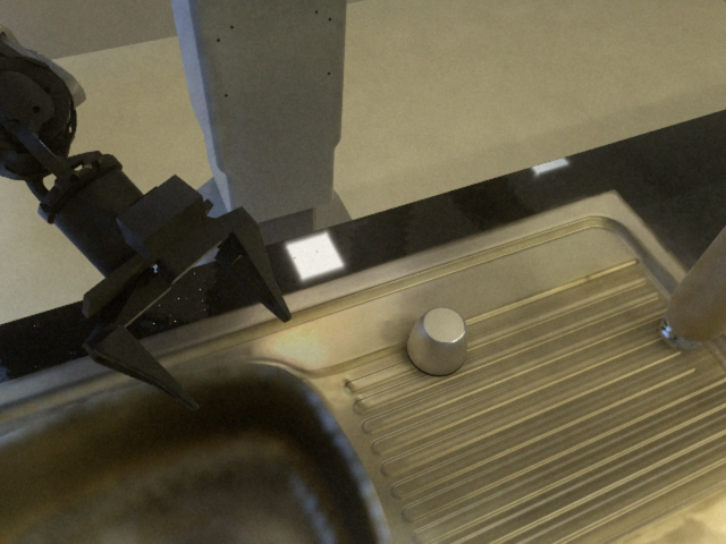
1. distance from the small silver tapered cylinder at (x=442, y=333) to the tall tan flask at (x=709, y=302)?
0.264 m
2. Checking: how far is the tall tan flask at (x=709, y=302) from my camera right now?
0.623 m
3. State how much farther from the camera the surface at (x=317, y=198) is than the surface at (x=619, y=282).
0.230 m
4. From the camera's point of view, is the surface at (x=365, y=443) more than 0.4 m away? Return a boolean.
true
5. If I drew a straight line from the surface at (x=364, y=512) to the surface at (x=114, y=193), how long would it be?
0.381 m
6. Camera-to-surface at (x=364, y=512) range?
0.604 m
